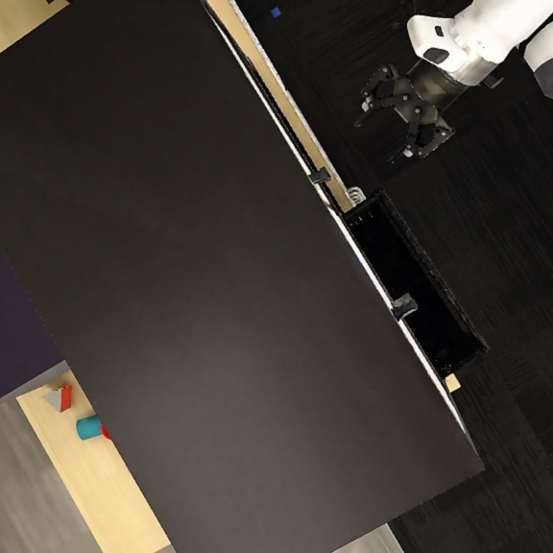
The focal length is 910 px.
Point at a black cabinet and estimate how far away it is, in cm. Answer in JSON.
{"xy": [153, 263], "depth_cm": 116.1}
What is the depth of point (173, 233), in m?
1.154
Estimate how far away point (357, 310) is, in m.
1.112
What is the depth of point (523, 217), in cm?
261.7
